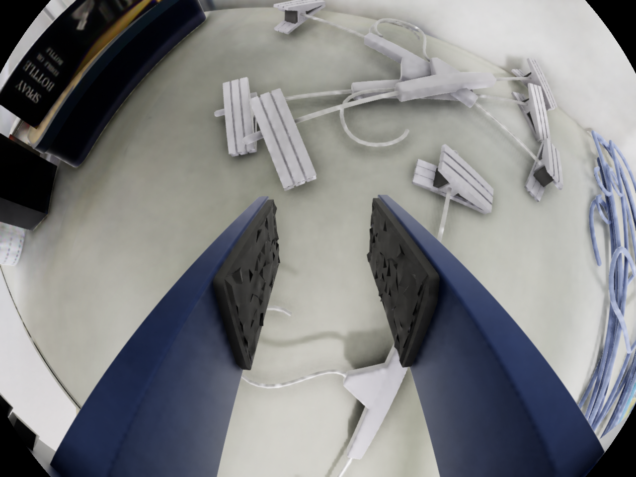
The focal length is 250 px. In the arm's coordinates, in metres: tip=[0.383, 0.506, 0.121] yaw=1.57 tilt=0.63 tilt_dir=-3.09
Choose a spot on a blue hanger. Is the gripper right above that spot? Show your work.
Blue hanger: at (591, 215)
Where the gripper would land: (326, 251)
Offset right in the image: about 0.249 m
Offset up in the image: about 0.021 m
Image right, in the arm's axes = (cos(yaw), sin(yaw)) = (cos(1.57), sin(1.57)) = (0.001, 1.000)
Image up, in the arm's axes = (-sin(yaw), cos(yaw)) = (-1.000, 0.001)
Move = offset right * image right + offset up * image up = 0.249 * (0.001, 1.000) + 0.021 * (-1.000, 0.001) = (-0.021, 0.249) m
New position = tip + move = (0.383, 0.506) + (-0.021, 0.249) = (0.362, 0.755) m
Length of the move = sqrt((-0.021)^2 + 0.249^2) = 0.250 m
Lined up (within 0.02 m)? 0.250 >= 0.02, so no
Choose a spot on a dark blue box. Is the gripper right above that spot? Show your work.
Dark blue box: at (69, 114)
Where the gripper would land: (326, 251)
Offset right in the image: about -0.228 m
Offset up in the image: about 0.119 m
Image right, in the arm's axes = (cos(yaw), sin(yaw)) = (cos(1.57), sin(1.57)) = (0.001, 1.000)
Image up, in the arm's axes = (-sin(yaw), cos(yaw)) = (-1.000, 0.001)
Move = offset right * image right + offset up * image up = -0.228 * (0.001, 1.000) + 0.119 * (-1.000, 0.001) = (-0.119, -0.228) m
New position = tip + move = (0.383, 0.506) + (-0.119, -0.228) = (0.264, 0.278) m
Length of the move = sqrt((-0.119)^2 + (-0.228)^2) = 0.257 m
Lined up (within 0.02 m)? 0.257 >= 0.02, so no
